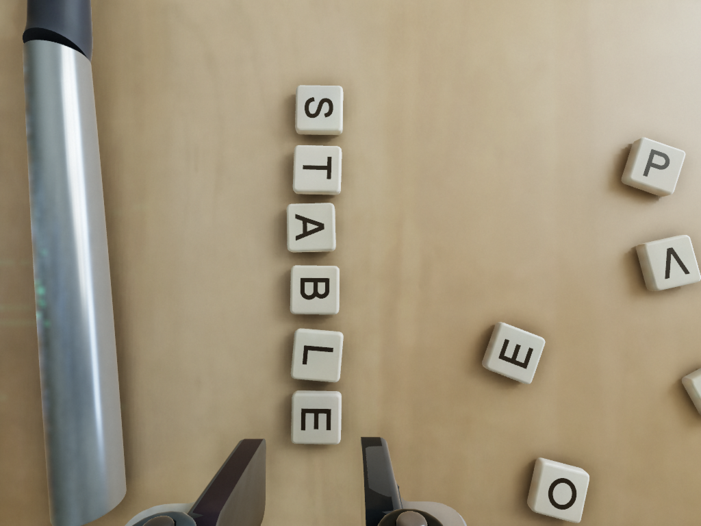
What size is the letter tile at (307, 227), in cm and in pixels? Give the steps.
True span ≈ 1.9 cm
Edge pixels: (286, 228), (335, 227)
Apparent span = √((335 - 286)² + (228 - 227)²) = 49 px
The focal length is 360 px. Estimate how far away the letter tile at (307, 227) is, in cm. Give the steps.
Distance = focal length × true span / apparent span = 360 × 1.9 / 49 = 14.0 cm
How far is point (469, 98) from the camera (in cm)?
14.6
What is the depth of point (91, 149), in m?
0.12
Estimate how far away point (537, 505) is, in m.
0.13
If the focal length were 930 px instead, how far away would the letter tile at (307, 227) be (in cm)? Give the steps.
Distance = focal length × true span / apparent span = 930 × 1.9 / 49 = 36.1 cm
